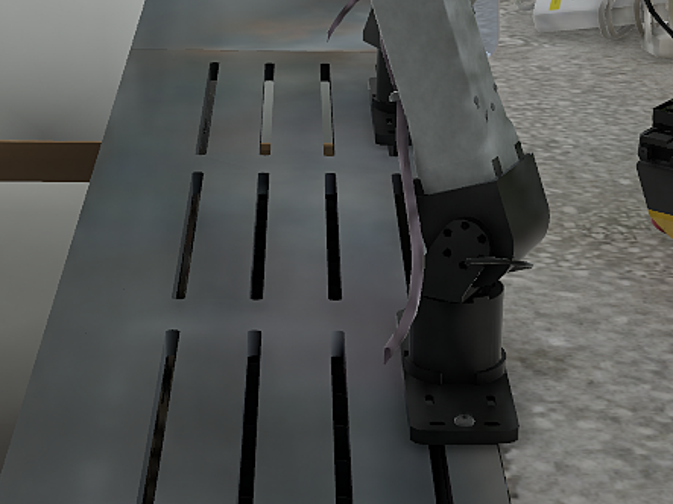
Q: what is distance of the spot at (11, 480) to the camera
Roughly is fine.
A: 4 ft
Q: What's the distance between the spot at (511, 195) and the spot at (11, 480)? Roughly is fine.
A: 1 ft
Q: The spot at (208, 503) is how far from the spot at (221, 166)? Roughly is fine.
A: 2 ft
Q: i need the depth for the spot at (511, 195)
Roughly is fine.
A: 4 ft
Q: Is the spot at (281, 445) farther from the camera than the spot at (221, 166), or is it the other way around?
A: The spot at (221, 166)
Q: Find the distance between the spot at (418, 421) and the camera. Roughly is fine.
A: 4 ft
Q: the depth at the spot at (430, 248)? Roughly is fine.
A: 4 ft
